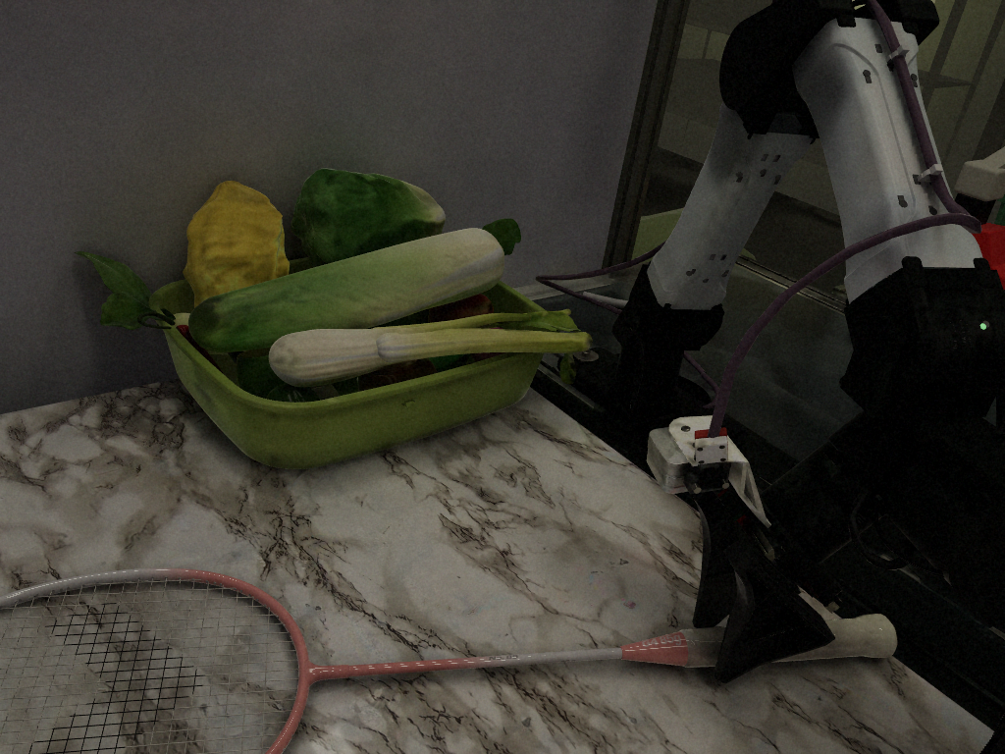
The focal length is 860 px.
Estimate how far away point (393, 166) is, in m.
0.96
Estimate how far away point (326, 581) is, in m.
0.62
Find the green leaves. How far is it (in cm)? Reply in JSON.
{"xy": [121, 278], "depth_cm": 77.4}
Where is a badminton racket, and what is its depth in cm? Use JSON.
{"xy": [693, 648], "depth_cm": 58.5}
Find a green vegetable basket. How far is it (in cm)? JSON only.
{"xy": [455, 396], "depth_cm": 78.6}
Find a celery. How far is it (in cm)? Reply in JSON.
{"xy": [311, 351], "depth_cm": 69.4}
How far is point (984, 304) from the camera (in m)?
0.48
